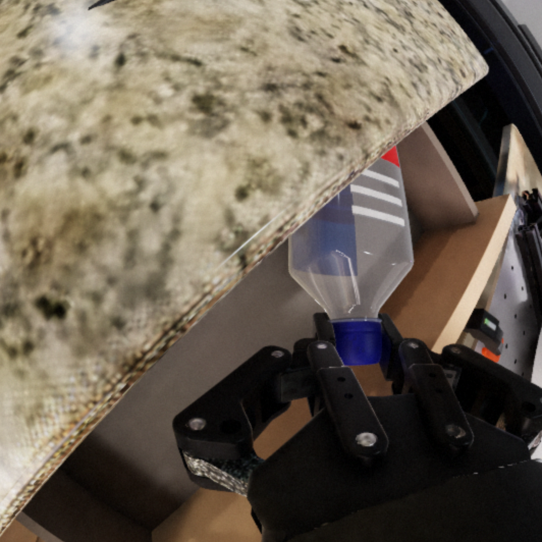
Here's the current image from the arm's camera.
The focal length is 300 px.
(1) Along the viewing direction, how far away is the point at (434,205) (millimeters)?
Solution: 249mm
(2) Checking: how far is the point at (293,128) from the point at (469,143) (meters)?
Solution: 1.025m
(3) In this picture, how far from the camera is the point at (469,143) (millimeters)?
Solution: 773mm
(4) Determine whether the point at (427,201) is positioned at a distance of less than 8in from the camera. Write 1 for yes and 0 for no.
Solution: 0
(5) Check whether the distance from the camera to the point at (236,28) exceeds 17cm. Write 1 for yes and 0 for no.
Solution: 0
